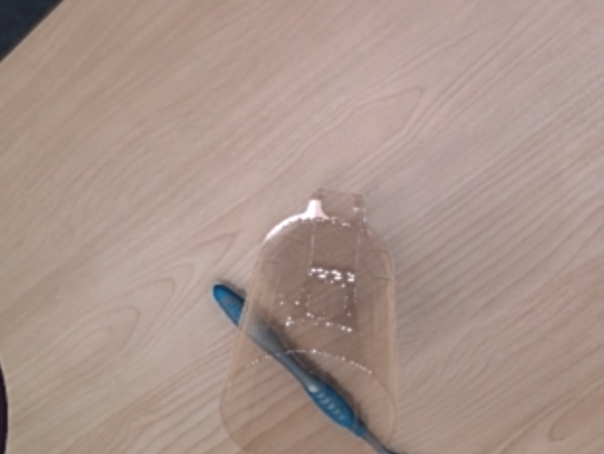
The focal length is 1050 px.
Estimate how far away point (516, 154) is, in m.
0.50
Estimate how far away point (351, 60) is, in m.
0.47
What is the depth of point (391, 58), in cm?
47.4
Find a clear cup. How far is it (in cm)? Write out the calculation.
Location: (320, 295)
Opposite edges: (236, 330), (396, 330)
Apparent size = 396 − 236 = 160 px
Actual size ≈ 7.2 cm
Distance = focal length × actual size ÷ apparent size = 1050 × 7.2 ÷ 160 = 47.2 cm
